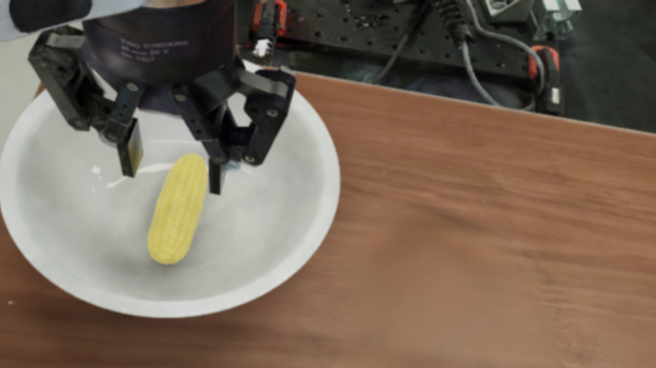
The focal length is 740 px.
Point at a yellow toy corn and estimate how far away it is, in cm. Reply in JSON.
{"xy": [180, 212], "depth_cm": 49.9}
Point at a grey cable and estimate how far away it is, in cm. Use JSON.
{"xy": [496, 36], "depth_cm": 70.6}
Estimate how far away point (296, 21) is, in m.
0.698
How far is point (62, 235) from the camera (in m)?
0.481
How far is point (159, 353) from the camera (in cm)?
48.1
